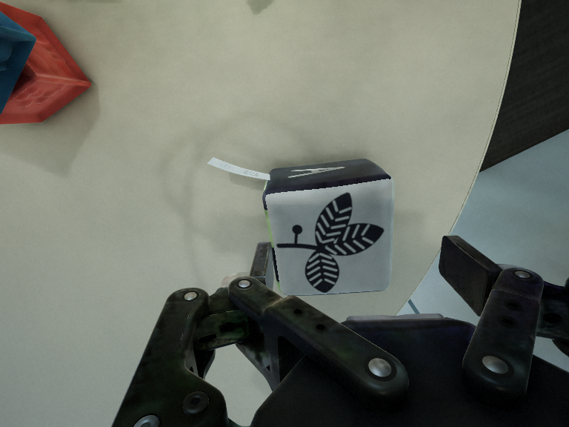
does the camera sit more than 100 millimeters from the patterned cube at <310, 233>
yes
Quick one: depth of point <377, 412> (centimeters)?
approx. 6.4 centimeters
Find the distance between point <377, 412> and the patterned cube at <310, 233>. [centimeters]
approx. 12.7 centimeters
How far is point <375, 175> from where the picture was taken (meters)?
approx. 0.181 meters
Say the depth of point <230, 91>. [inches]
approx. 9.3 inches
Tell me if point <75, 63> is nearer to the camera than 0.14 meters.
no
